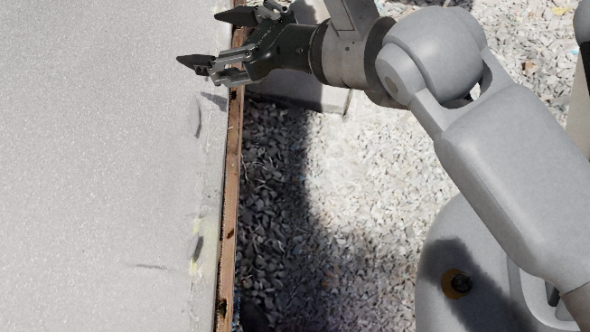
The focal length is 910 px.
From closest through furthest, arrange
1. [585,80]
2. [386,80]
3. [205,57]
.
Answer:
[386,80], [205,57], [585,80]

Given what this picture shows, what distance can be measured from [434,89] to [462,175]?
82mm

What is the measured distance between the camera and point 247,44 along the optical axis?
0.972 meters

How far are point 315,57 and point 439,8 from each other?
5.22 inches

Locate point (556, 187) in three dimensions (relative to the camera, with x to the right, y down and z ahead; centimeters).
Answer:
(23.0, 1.9, 80.9)

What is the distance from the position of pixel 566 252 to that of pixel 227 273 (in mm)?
935

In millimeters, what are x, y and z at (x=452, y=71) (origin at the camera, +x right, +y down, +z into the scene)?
(142, -85, 827)

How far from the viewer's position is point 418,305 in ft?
6.062

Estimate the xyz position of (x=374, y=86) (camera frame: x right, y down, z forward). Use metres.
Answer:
(0.078, -0.078, 0.893)

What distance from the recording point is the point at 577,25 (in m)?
1.274

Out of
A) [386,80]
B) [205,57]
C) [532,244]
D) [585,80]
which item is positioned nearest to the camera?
[532,244]

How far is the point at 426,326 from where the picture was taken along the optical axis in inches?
69.63

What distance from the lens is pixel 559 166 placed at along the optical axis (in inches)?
32.05

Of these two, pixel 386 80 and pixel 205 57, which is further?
pixel 205 57

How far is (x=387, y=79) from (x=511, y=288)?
974 mm

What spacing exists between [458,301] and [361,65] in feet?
3.148

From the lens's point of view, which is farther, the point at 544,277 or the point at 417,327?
the point at 417,327

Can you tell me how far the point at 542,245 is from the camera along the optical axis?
799 millimetres

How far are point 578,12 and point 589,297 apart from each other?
590 millimetres

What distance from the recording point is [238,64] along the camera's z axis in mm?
1844

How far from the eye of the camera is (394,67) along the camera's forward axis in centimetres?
83.4

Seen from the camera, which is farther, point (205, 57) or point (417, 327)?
point (417, 327)

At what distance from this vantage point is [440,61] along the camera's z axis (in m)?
0.822
